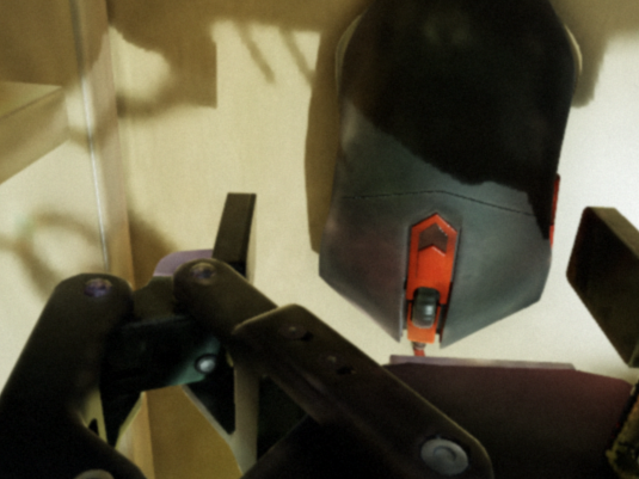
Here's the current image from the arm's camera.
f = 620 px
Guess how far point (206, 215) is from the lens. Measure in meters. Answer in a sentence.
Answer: Measured from the camera, point (206, 215) is 0.221 metres away.
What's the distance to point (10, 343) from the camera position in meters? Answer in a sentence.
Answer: In this image, the depth of point (10, 343) is roughly 0.242 metres.
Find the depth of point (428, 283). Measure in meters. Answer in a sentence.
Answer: From where the picture was taken, point (428, 283) is about 0.183 metres away.
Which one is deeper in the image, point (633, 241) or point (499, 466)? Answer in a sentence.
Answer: Between point (499, 466) and point (633, 241), the more distant from the lens is point (633, 241).
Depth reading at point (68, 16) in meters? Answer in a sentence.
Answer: Relative to the camera, point (68, 16) sits at a depth of 0.175 metres.
